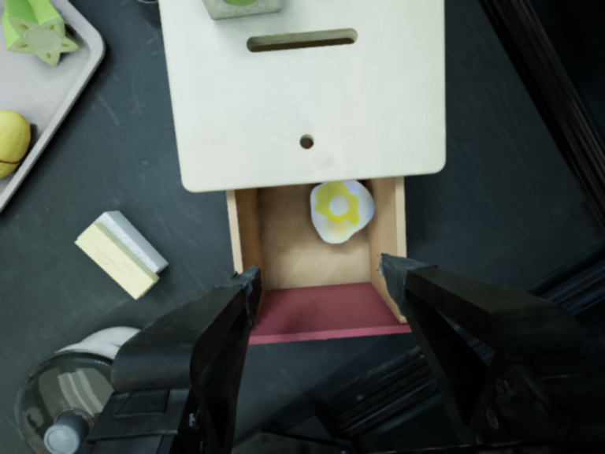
Question: how should the end effector move to reach the yellow block at pixel (128, 273), relative to itself
(Unit: mm)
Answer: Left by 160 mm, then down by 67 mm, then forward by 87 mm

Question: In 3D, how far are the fingertips from the green toy vegetable (mm)?
Answer: 291 mm

Question: Figure out if the end effector must move up or down in its own image frame to point at the surface at (97, 121).
Answer: Up

Question: L/R offset to the toy fried egg from the tips (mm)?
Answer: Right by 29 mm

